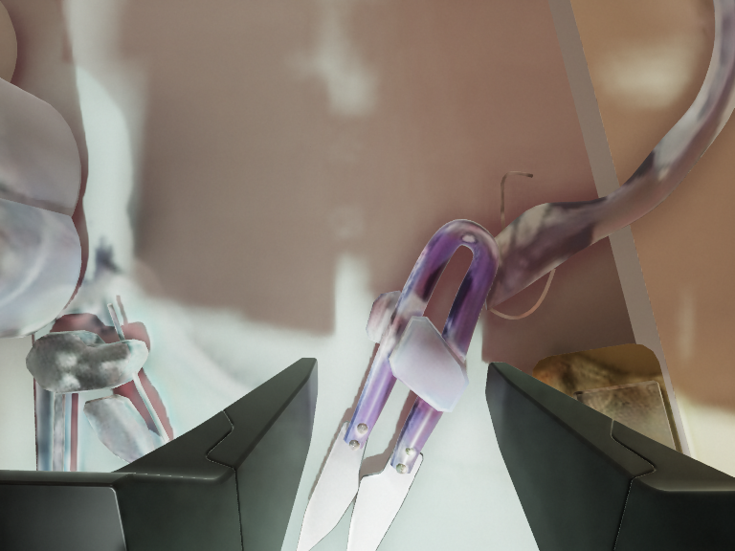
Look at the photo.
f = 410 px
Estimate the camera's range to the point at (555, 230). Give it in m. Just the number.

0.112

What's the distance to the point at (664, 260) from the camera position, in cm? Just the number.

11.3

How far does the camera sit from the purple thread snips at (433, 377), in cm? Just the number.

10.9

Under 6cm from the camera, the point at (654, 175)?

No

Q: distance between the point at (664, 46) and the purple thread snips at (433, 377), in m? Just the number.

0.116

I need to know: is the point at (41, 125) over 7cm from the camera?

Yes

